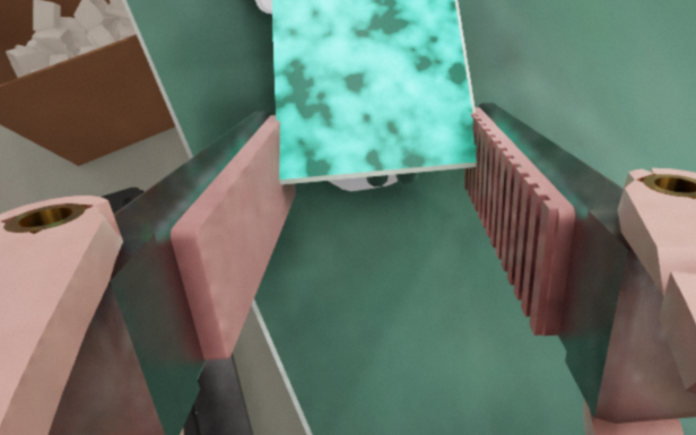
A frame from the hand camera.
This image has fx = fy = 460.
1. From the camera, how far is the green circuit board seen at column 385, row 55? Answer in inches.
~4.0 in
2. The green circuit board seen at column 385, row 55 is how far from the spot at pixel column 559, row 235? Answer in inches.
~2.5 in
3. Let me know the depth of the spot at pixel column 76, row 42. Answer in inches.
~34.3 in
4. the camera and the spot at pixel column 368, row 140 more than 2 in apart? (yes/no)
yes
